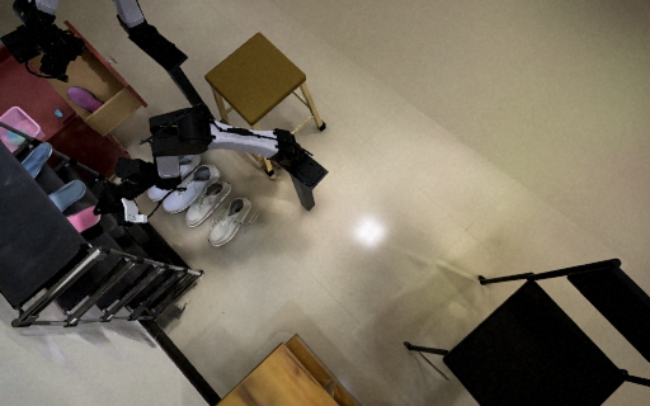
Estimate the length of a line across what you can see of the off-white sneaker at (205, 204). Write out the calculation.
True size ≈ 24.0 cm
Endpoints: (188, 224), (225, 182)
Size in the image = √((225 - 188)² + (224 - 182)²) = 56 px
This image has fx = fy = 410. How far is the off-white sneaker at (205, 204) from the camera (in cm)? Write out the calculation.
Distance from the camera = focal length × true size / size in the image = 410 × 24.0 / 56 = 175.7 cm
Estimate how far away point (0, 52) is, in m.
1.57
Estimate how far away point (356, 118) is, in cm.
190.3
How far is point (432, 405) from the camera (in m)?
1.58
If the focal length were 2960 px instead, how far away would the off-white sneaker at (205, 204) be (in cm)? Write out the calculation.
Distance from the camera = focal length × true size / size in the image = 2960 × 24.0 / 56 = 1268.6 cm
